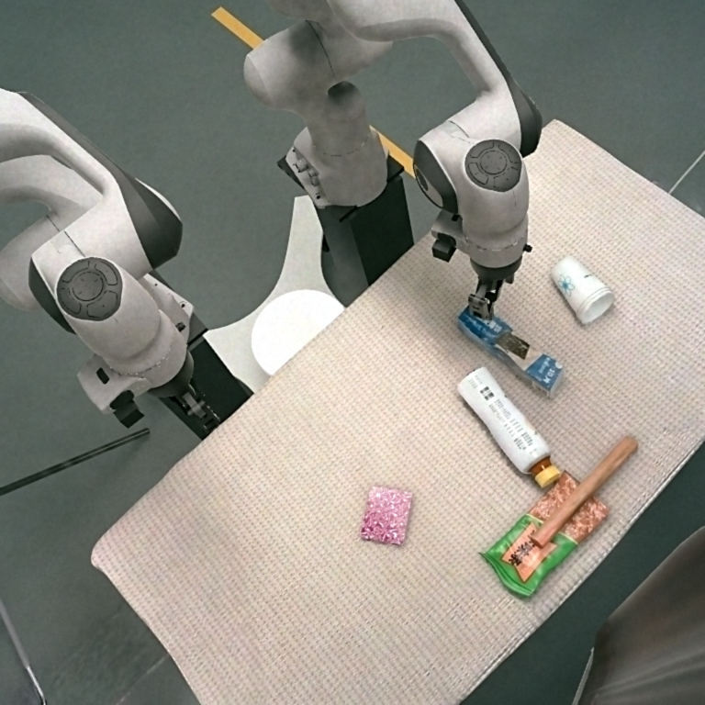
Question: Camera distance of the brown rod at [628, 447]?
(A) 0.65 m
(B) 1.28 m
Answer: B

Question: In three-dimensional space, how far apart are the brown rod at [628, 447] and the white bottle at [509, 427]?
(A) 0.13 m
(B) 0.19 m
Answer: B

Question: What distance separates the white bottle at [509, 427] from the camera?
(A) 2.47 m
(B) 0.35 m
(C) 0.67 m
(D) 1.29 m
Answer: D

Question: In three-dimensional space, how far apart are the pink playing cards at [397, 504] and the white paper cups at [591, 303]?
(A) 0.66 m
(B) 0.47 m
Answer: B

